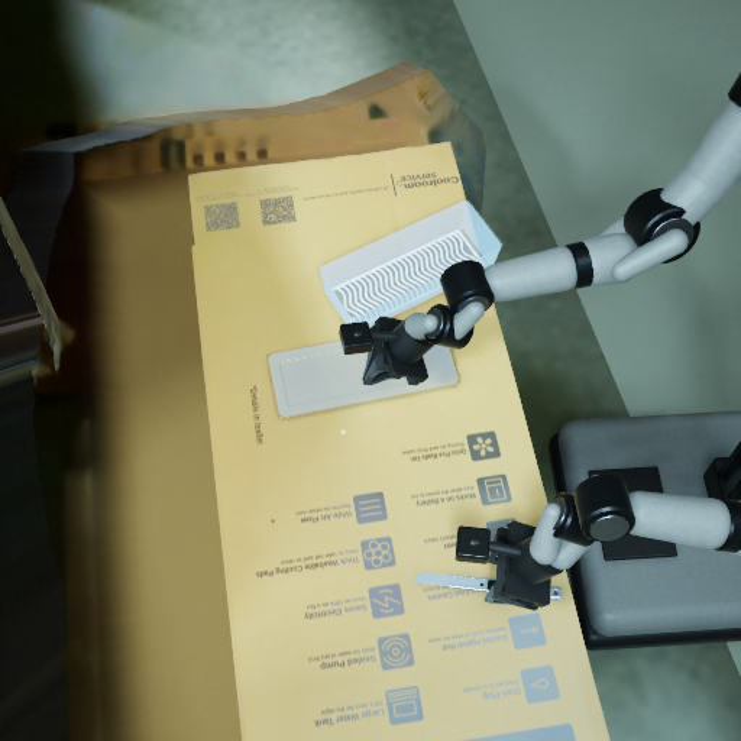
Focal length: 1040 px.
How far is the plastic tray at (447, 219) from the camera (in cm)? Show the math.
True size ≈ 12.4 cm
Opposite edges: (396, 229), (428, 299)
Size in the image = √((428 - 396)² + (299 - 229)²) = 77 px
Depth = focal length × true size / size in the image = 1040 × 12.4 / 77 = 167.5 cm
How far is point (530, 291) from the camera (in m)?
1.429
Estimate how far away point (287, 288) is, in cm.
169.6
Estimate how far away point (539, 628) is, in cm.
142.4
